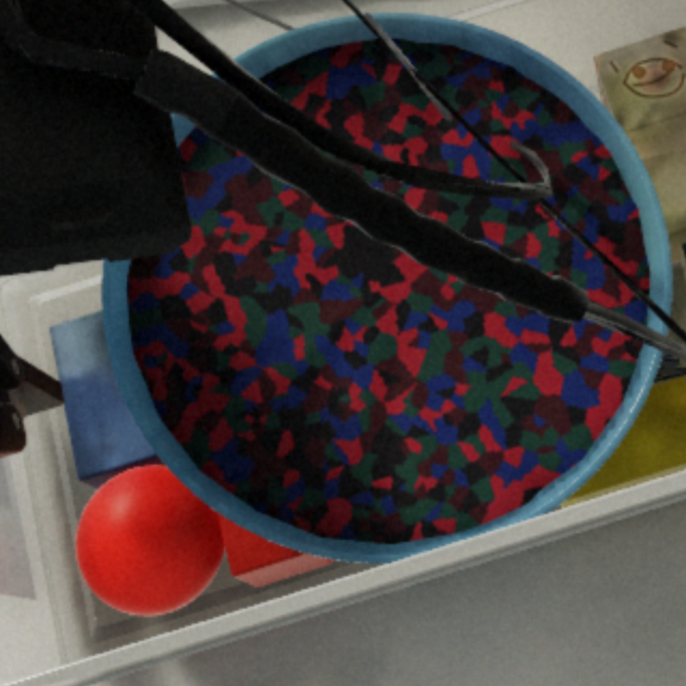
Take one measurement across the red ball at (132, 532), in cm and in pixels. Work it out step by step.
Physical size ≈ 4.8 cm
Endpoints: (92, 496), (199, 593)
Apparent size = √((199 − 92)² + (593 − 496)²) = 144 px
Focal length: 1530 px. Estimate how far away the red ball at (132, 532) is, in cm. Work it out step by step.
Depth = focal length × physical size ÷ apparent size = 1530 × 4.8 ÷ 144 = 51.0 cm
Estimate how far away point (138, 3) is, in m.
0.296
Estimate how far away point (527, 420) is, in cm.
46.8
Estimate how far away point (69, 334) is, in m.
0.531
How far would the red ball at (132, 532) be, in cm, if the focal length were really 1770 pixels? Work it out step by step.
Depth = focal length × physical size ÷ apparent size = 1770 × 4.8 ÷ 144 = 59.0 cm
